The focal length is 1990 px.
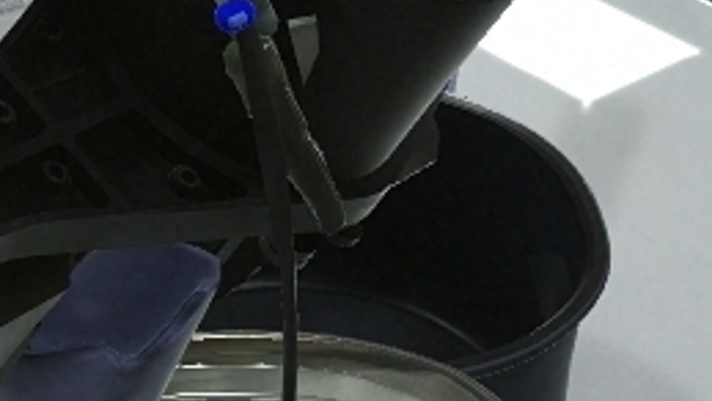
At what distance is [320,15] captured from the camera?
279 millimetres

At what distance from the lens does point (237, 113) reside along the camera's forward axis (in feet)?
0.96

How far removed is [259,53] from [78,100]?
4.8 cm

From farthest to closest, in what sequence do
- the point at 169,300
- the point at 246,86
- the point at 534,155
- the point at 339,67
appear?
1. the point at 534,155
2. the point at 169,300
3. the point at 339,67
4. the point at 246,86

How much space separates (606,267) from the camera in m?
0.58

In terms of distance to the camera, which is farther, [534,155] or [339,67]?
[534,155]

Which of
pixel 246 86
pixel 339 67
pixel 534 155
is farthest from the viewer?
pixel 534 155

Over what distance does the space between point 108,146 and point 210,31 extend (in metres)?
0.02

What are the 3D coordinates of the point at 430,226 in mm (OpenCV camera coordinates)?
(25, 9, 681)

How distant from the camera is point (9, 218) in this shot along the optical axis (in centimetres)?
27.1

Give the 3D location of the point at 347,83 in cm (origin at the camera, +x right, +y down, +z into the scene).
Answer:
(-0.1, -1.7, 28.8)

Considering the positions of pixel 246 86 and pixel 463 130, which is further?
pixel 463 130

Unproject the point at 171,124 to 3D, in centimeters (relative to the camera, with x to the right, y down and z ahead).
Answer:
(-2.7, -1.1, 29.5)

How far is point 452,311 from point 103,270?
316 millimetres

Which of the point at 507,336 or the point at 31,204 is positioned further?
the point at 507,336

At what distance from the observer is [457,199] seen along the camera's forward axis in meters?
0.67

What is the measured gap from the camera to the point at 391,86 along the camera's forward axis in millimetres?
292

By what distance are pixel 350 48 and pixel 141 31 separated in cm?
3.3

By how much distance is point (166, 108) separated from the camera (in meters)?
0.29

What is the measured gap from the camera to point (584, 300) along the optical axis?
1.867 ft

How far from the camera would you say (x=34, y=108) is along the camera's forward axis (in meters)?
0.28

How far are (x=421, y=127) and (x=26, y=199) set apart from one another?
0.261 feet
